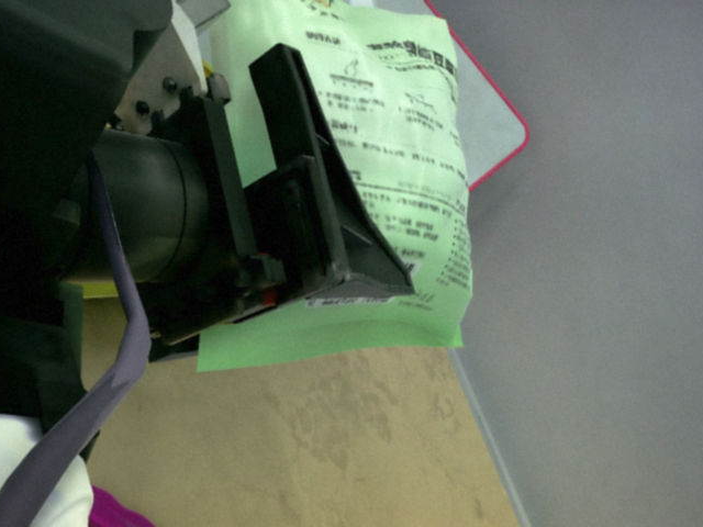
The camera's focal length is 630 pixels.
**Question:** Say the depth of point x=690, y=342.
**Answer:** In this image, the depth of point x=690, y=342 is roughly 27.7 inches.

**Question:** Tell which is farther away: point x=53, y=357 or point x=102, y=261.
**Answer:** Between point x=102, y=261 and point x=53, y=357, the one that lies farther from the camera is point x=102, y=261.

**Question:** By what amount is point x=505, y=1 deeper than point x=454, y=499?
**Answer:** From the camera, point x=505, y=1 is more distant than point x=454, y=499 by 7.0 inches.

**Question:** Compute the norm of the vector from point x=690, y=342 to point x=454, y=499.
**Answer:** Point x=690, y=342 and point x=454, y=499 are 12.7 inches apart.

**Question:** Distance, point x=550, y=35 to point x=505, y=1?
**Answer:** As the crow flies, point x=550, y=35 to point x=505, y=1 is 3.9 inches.

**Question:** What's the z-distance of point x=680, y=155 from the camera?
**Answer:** Relative to the camera, point x=680, y=155 sits at a depth of 28.6 inches.

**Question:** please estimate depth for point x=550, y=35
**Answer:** Looking through the camera, point x=550, y=35 is about 33.5 inches away.

